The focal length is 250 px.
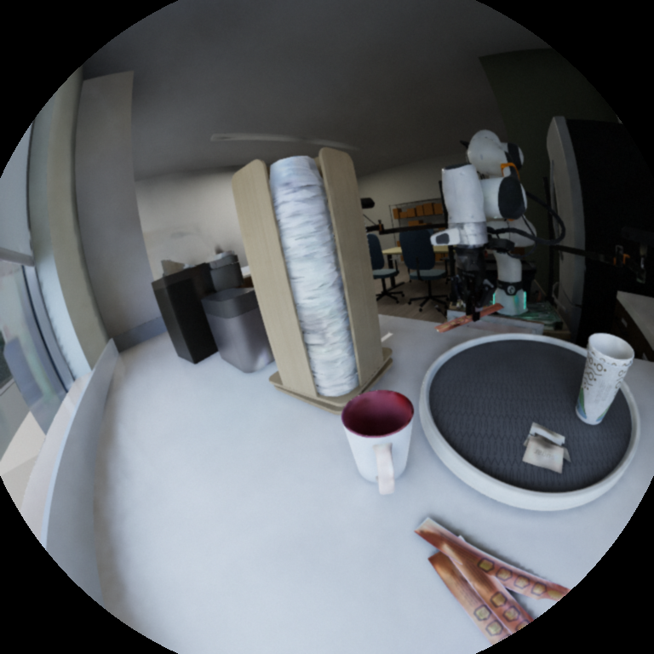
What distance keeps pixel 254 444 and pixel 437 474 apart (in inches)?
12.27

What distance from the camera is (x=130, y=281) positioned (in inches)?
46.62

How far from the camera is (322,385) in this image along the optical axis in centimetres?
45.1

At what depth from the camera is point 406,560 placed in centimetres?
17.5

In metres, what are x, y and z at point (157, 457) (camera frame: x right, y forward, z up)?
(-0.348, 0.377, -0.269)

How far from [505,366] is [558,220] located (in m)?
0.361

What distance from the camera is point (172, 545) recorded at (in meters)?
0.202

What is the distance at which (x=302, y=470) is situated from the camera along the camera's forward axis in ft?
1.101

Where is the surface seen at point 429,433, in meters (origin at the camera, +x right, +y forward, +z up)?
(0.151, 0.320, -0.157)

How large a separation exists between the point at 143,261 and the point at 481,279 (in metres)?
1.700

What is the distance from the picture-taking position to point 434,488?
0.257 meters

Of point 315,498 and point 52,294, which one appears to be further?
point 52,294

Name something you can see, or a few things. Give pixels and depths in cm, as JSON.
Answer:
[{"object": "wooden cup dispenser", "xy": [343, 212], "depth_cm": 37.2}, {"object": "chopstick pack", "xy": [466, 565], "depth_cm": 14.0}, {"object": "round grey tray", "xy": [543, 384], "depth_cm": 32.7}, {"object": "orange packet", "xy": [440, 561], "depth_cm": 15.9}, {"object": "patterned white paper cup", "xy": [593, 405], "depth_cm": 19.7}]

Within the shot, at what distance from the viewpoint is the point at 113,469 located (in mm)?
331

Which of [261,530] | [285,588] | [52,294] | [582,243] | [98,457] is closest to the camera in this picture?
[285,588]

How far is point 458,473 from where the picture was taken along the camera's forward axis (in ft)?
0.818

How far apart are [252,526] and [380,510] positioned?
0.561 ft

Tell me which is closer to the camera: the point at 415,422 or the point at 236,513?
the point at 236,513
